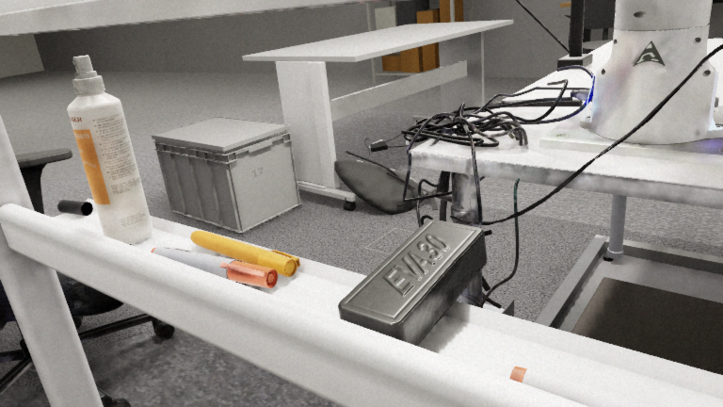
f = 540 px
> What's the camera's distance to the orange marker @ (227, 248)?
Roughly 49.2cm.
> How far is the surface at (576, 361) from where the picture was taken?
Roughly 32.1cm.
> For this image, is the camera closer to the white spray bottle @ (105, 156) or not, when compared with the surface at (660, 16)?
Yes.
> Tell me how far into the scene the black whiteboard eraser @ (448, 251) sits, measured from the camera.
Roughly 38.5cm.
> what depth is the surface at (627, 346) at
Roughly 127.4cm.
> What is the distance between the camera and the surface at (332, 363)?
Roughly 33.2cm.
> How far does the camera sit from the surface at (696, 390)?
Roughly 29.0cm.
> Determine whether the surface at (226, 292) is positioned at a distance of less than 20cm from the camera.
No.
